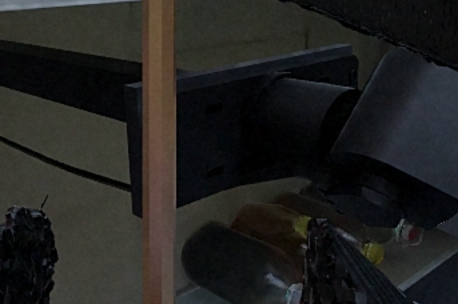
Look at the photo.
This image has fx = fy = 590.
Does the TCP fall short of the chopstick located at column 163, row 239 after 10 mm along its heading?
Yes
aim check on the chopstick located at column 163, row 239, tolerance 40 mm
Yes
